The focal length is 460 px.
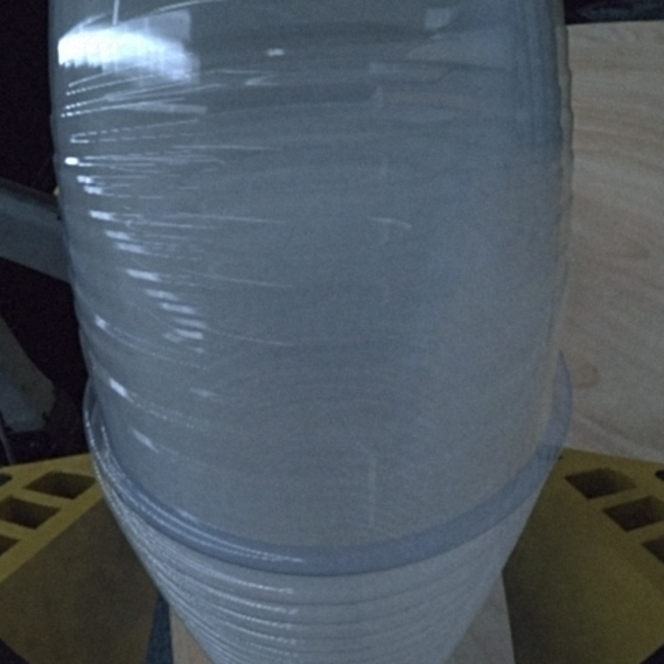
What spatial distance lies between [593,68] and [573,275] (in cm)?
17.9

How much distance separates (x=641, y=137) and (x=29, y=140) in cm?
151.8

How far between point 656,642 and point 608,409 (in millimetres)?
152

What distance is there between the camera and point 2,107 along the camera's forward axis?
1.030 meters

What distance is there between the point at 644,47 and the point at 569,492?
12.73 inches

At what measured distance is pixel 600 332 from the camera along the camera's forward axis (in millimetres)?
184

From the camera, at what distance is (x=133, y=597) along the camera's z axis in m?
0.071

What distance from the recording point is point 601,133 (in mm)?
229

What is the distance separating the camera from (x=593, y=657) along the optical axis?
4.6 centimetres

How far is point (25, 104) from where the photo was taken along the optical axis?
1.066m

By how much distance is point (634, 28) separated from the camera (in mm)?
232

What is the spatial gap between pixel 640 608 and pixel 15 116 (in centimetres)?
159.9

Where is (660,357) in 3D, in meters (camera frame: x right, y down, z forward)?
(0.136, 0.014, 0.155)

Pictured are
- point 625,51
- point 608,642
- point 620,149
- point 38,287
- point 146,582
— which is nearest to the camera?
point 608,642

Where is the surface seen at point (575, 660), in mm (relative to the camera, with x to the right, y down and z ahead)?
(37, 51, 50)

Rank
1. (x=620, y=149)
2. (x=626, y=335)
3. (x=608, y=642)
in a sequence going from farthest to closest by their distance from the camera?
(x=620, y=149), (x=626, y=335), (x=608, y=642)

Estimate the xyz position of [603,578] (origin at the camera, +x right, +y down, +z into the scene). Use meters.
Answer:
(0.036, 0.034, 0.048)

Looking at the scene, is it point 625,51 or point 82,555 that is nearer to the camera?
point 82,555

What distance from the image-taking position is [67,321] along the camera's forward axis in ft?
4.600

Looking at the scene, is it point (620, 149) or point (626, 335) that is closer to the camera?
point (626, 335)

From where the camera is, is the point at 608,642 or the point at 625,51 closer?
the point at 608,642

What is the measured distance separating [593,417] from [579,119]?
7.85 inches

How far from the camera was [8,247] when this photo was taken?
300 millimetres
